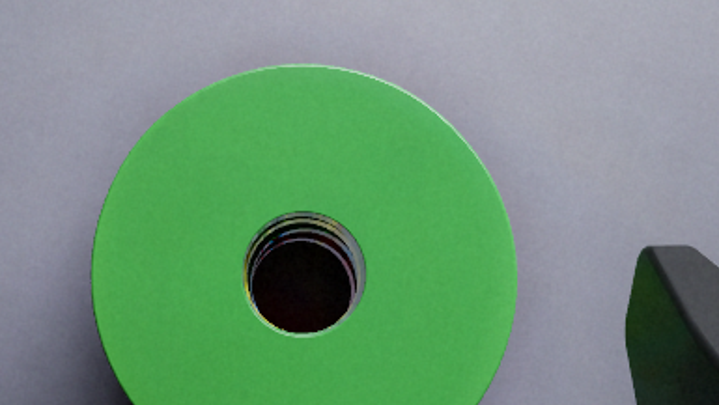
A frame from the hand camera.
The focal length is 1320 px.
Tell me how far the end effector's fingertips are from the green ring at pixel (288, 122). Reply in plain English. About 1.3 inches.
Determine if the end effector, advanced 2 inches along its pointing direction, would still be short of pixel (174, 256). Nope.
